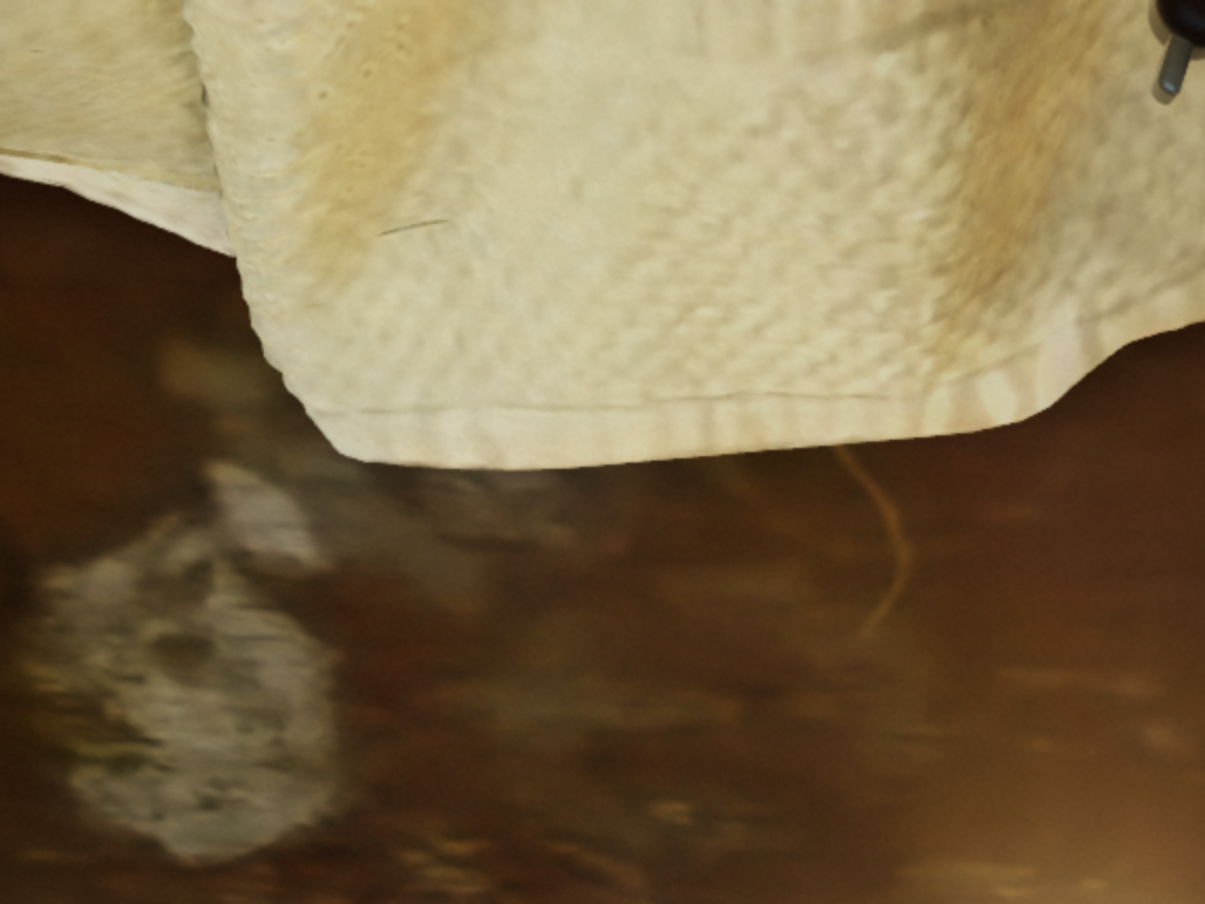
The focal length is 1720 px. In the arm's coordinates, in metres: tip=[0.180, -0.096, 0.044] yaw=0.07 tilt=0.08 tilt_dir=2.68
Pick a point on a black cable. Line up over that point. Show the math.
Black cable: at (1176, 36)
Spot straight below the gripper: (632, 219)
Error right in the picture ≈ 0.048 m
Error up in the picture ≈ 0.026 m
Picture right, in the arm's axes = (cos(yaw), sin(yaw)) = (cos(0.07), sin(0.07)) = (0.998, 0.070)
Picture up, in the arm's axes = (-sin(yaw), cos(yaw)) = (-0.070, 0.998)
Move = error right × picture right + error up × picture up = 0.048 × (0.998, 0.070) + 0.026 × (-0.070, 0.998) = (0.046, 0.029) m
Goal = tip + move = (0.180, -0.096) + (0.046, 0.029) = (0.226, -0.067) m
Distance to move = √(0.046² + 0.029²) = 0.054 m
Lined up before moving (within 0.02 m)? 0.054 ≥ 0.02, so no
